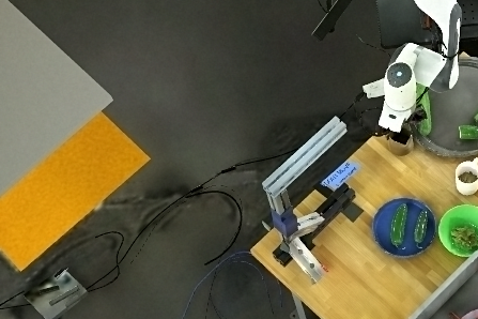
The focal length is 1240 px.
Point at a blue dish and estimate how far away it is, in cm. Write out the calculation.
Position in the image: (413, 204)
Endpoints: (372, 228), (436, 228)
Span in the image = 436 - 372 = 64 px
Actual span ≈ 18.5 cm
Distance from the camera = focal length * actual span / span in the image = 1240 * 18.5 / 64 = 358.4 cm
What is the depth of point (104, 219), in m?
4.505
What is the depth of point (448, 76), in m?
3.346
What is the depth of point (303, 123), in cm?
460.8
